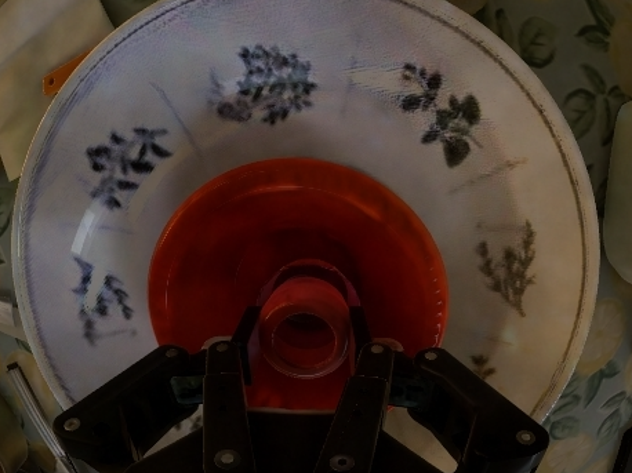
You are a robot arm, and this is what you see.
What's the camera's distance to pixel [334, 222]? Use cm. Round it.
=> 19 cm
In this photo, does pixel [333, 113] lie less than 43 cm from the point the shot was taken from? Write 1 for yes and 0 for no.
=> 1
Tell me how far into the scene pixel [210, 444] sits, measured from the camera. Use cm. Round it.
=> 7 cm
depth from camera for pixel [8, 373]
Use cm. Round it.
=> 23 cm
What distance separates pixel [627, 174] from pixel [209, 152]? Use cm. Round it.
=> 28 cm
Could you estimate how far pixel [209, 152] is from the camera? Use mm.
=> 197 mm
